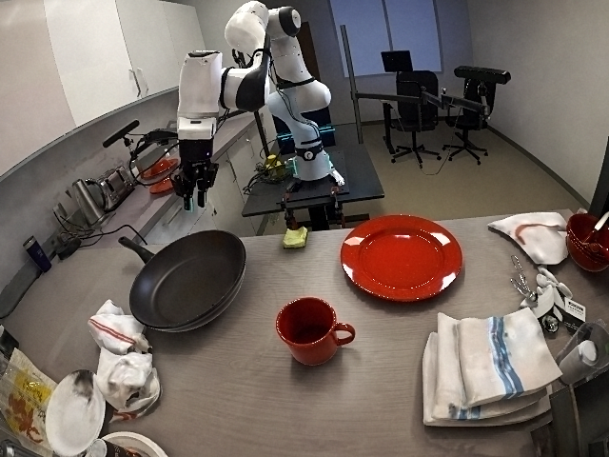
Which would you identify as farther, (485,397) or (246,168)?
(246,168)

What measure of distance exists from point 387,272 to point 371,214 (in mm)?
1813

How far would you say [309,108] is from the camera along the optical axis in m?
0.94

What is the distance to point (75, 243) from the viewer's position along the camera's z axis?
923 mm

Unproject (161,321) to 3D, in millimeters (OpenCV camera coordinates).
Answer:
(-321, 208, 509)

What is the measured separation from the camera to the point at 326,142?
58.99 inches

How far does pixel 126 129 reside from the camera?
83.0 centimetres

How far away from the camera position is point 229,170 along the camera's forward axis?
1773mm

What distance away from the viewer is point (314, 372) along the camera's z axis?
0.38m

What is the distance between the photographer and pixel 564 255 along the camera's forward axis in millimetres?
387

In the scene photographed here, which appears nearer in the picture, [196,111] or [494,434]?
[494,434]

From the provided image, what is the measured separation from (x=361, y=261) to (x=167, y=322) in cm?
44.5

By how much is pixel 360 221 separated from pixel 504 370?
6.570ft

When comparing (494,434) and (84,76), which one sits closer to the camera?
(494,434)

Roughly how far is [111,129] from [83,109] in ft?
1.92

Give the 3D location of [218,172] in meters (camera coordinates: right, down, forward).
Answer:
(-0.553, -0.358, 1.615)

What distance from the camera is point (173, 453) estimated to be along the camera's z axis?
27.5cm
